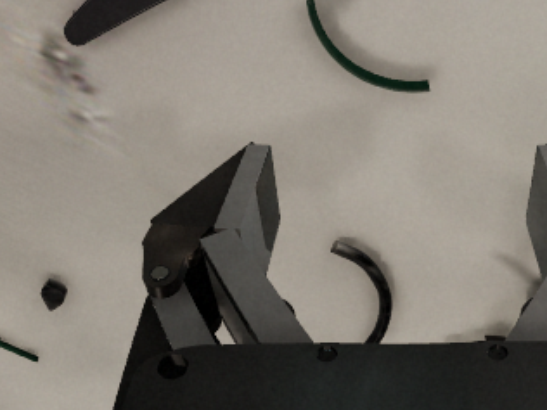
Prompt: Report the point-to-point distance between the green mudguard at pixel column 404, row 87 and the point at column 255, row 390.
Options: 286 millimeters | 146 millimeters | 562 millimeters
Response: 146 millimeters

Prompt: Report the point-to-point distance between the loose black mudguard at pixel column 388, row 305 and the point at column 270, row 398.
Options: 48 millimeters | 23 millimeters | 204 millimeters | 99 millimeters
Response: 204 millimeters

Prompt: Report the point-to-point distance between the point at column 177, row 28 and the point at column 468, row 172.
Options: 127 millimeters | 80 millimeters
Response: 127 millimeters

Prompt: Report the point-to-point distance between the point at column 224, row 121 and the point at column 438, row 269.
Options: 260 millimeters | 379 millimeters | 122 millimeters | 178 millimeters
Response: 122 millimeters

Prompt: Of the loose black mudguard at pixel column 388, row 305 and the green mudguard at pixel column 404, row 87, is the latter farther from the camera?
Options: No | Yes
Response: No

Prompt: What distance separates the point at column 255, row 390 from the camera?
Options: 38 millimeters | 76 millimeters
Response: 76 millimeters

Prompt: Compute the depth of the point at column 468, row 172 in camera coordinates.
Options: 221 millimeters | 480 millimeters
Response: 221 millimeters

